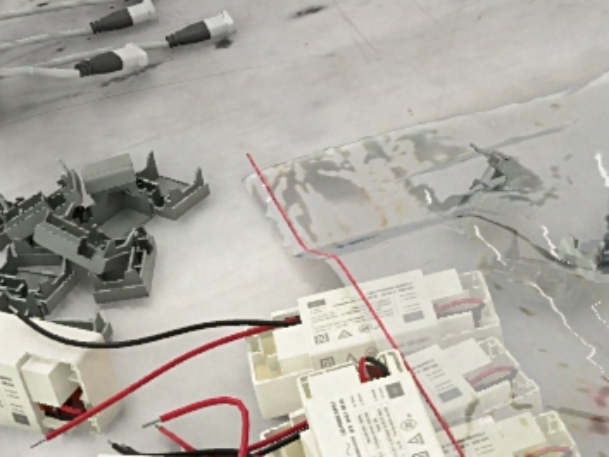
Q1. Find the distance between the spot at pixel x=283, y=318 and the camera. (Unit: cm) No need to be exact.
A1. 71 cm

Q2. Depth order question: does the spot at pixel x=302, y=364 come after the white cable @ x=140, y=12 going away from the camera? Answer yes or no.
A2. no

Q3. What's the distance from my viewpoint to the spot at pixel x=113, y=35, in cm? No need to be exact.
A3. 101 cm

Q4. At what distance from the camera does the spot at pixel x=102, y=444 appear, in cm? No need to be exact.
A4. 70 cm

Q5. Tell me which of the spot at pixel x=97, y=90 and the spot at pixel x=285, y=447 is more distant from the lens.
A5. the spot at pixel x=97, y=90

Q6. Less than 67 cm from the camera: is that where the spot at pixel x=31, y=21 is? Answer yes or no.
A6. no

